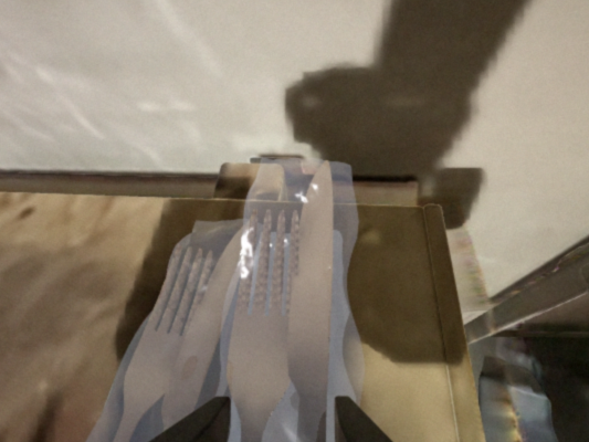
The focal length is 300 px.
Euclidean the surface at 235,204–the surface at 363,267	7.7 centimetres.
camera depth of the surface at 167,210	17.4 centimetres.
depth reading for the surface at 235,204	17.2 centimetres.
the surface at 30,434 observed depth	12.7 centimetres.
